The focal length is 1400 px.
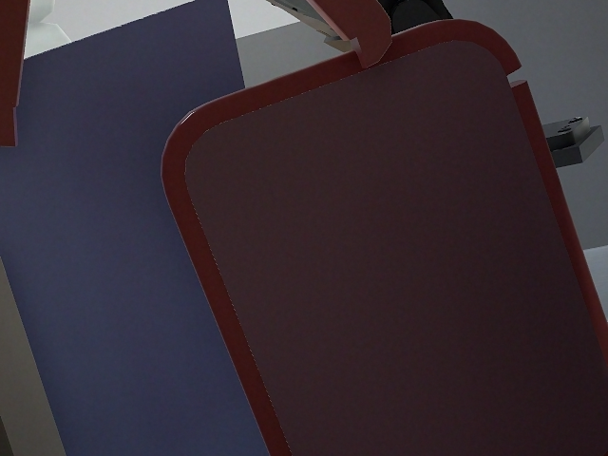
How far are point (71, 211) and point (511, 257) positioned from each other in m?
0.13

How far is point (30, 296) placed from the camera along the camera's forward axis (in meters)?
0.43

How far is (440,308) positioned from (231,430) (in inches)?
3.81

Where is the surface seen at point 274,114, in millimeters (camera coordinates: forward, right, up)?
(399, -9, 32)

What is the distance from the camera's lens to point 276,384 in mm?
409

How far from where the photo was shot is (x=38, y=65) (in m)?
0.42

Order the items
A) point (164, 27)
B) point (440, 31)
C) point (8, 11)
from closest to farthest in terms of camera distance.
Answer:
1. point (8, 11)
2. point (440, 31)
3. point (164, 27)

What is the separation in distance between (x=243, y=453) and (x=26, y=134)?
134 mm

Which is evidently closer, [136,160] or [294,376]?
[294,376]

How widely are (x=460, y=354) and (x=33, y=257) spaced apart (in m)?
0.13

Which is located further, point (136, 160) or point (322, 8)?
point (136, 160)

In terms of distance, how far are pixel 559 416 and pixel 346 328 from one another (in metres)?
0.07

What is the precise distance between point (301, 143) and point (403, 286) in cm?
5.2

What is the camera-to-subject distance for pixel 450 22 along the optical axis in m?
0.41

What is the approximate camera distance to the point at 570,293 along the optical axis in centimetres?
41.9

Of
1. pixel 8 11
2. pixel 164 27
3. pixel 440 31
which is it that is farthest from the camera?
pixel 164 27

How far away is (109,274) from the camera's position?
438mm

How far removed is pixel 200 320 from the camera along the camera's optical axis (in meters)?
0.46

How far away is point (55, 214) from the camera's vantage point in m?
0.43

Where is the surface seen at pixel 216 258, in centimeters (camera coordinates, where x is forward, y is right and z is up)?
(40.2, -2.5, -0.9)

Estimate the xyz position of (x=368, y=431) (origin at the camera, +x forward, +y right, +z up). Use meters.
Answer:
(0.415, 0.019, -0.060)

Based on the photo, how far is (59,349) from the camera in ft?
1.42
